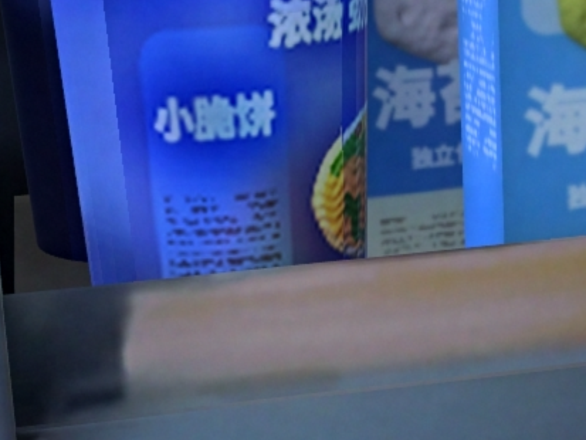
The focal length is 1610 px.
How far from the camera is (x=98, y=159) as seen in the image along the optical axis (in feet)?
1.424

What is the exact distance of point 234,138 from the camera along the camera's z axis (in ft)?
1.371

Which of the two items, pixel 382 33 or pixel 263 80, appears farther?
pixel 382 33

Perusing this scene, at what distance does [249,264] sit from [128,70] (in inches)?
2.37

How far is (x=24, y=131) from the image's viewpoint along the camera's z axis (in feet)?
1.781

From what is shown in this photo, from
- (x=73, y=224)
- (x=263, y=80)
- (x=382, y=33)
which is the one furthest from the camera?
(x=73, y=224)

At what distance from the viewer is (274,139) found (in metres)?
0.421

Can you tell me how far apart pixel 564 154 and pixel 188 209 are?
0.100 m

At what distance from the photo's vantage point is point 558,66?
1.374 feet

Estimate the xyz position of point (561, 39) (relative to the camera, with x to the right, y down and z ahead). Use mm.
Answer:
(70, -47, 417)

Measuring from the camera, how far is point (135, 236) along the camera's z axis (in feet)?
1.419

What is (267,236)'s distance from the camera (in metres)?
0.428

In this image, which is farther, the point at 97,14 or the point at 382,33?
the point at 382,33

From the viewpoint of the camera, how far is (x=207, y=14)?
16.06 inches

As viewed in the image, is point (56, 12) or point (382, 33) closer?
point (56, 12)

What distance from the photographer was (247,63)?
41.3cm

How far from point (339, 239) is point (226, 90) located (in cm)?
5.6

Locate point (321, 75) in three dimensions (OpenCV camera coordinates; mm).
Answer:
(7, -38, 424)

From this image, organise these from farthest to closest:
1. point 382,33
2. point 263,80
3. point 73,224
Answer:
point 73,224 > point 382,33 > point 263,80

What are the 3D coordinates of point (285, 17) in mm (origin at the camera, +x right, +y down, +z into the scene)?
(-2, -52, 414)

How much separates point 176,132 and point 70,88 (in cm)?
3.9

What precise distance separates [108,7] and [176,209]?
0.181 feet

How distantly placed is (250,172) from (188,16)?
0.145 ft
